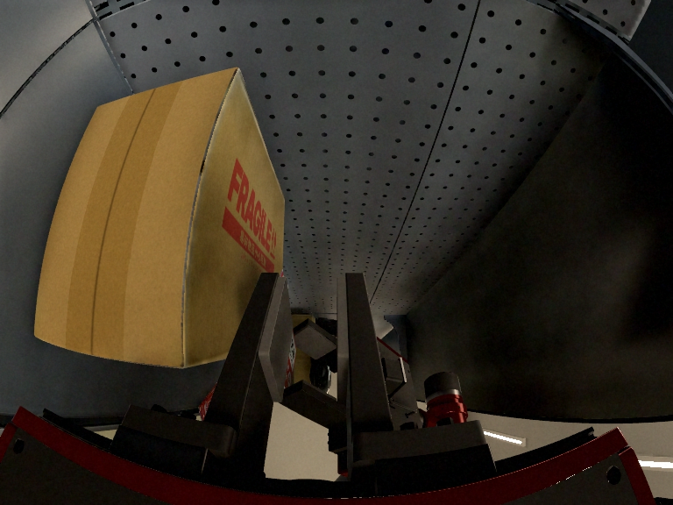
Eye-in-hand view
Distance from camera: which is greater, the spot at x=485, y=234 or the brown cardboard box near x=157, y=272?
The spot at x=485, y=234.
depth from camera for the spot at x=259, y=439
6.7 cm.
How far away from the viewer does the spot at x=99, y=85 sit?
15.3 cm.
